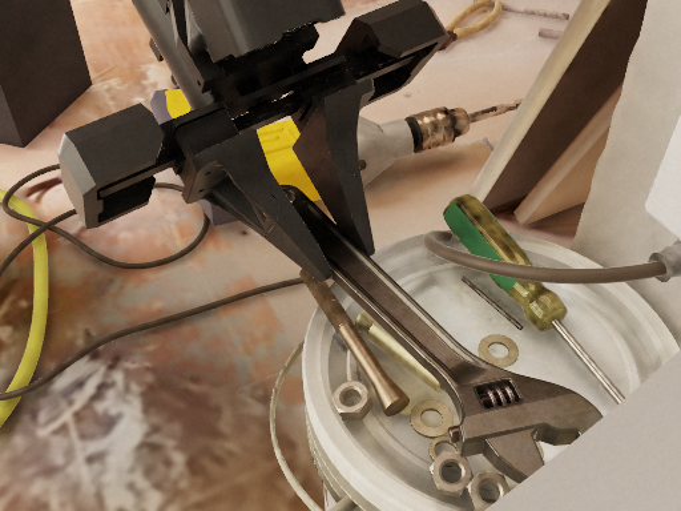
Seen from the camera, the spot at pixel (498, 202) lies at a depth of 750 millimetres.
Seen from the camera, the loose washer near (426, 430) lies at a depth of 327 millimetres.
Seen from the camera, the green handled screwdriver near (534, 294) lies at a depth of 360 millimetres.
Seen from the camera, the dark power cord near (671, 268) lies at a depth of 277 millimetres.
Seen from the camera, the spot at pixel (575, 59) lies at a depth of 555 millimetres.
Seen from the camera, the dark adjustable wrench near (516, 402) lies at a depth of 281 millimetres.
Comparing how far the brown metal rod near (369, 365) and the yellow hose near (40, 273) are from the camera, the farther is the yellow hose.
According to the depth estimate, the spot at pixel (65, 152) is 291 millimetres from the camera.
